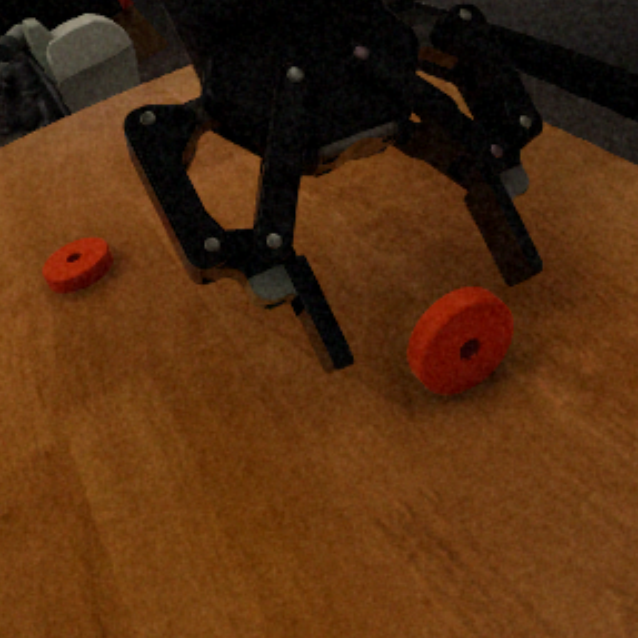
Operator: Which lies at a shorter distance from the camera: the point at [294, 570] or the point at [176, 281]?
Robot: point at [294, 570]
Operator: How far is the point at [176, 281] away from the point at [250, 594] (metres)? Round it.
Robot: 0.17
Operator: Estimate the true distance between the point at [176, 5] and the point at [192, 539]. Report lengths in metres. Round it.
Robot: 0.18
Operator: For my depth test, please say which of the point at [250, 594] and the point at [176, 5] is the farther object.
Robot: point at [176, 5]
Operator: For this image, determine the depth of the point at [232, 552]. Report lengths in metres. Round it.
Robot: 0.20
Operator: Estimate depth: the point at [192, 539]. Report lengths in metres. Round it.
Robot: 0.21
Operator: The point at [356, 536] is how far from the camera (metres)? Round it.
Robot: 0.20
